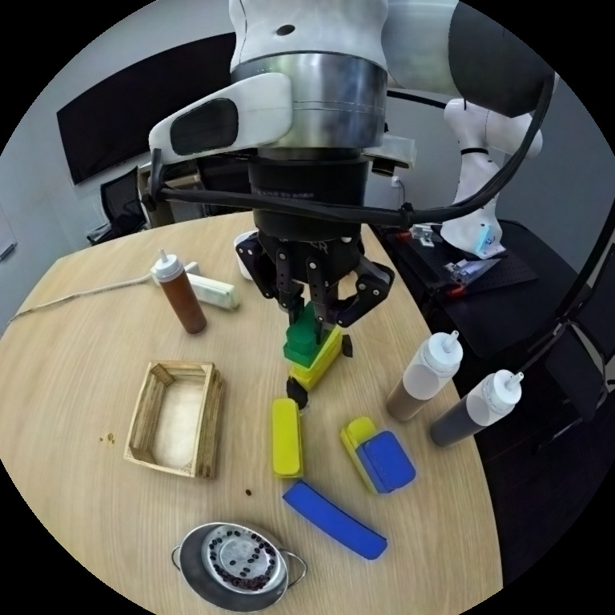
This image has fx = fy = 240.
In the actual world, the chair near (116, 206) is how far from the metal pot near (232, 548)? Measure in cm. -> Somewhere around 201.1 cm.
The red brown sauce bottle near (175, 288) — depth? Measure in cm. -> Estimated at 32.9 cm.
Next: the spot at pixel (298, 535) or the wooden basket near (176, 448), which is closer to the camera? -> Closer: the spot at pixel (298, 535)
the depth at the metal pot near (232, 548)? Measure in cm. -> Roughly 16.9 cm from the viewpoint.
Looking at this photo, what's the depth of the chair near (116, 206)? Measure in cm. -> Maybe 124.2 cm.
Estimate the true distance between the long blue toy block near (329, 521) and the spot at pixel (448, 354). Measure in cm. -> My estimate is 20.4 cm.
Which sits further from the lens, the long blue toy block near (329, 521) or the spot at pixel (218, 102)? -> The long blue toy block near (329, 521) sits farther back.
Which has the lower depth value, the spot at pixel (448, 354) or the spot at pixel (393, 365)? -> The spot at pixel (448, 354) is closer to the camera.
